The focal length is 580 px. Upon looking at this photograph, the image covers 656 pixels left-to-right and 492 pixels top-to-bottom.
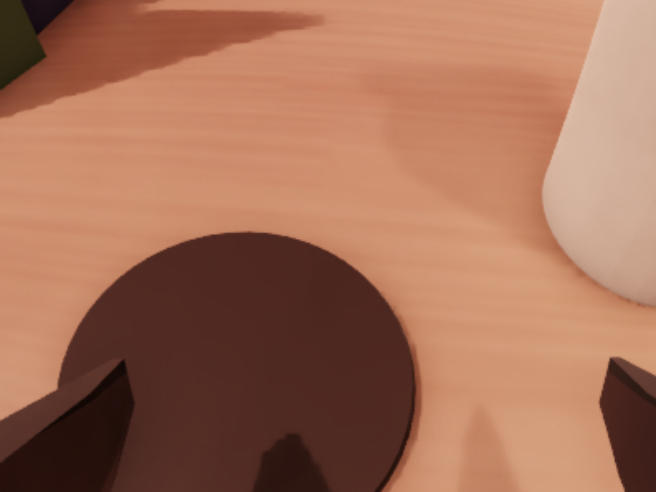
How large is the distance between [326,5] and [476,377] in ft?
0.622

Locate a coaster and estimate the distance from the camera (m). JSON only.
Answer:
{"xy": [288, 369], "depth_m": 0.139}

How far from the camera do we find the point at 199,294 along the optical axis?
15.4 cm

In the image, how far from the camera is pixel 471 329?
0.148 metres

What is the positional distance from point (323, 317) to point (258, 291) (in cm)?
1.9

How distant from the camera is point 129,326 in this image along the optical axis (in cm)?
14.8

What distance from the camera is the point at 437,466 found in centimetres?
12.6

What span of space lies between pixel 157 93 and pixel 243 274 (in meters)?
0.102

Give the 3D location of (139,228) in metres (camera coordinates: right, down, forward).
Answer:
(-0.059, -0.005, 0.175)

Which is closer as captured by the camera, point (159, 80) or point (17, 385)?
point (17, 385)

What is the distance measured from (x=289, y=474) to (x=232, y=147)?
114 millimetres

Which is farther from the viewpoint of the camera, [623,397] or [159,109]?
[159,109]

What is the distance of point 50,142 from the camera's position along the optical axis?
20.4cm

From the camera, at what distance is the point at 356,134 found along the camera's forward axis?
19.6cm

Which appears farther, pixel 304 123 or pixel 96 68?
pixel 96 68

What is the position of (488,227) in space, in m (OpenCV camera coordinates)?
(0.048, -0.006, 0.169)

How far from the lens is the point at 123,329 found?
0.148m

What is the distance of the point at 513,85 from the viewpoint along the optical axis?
0.212 metres
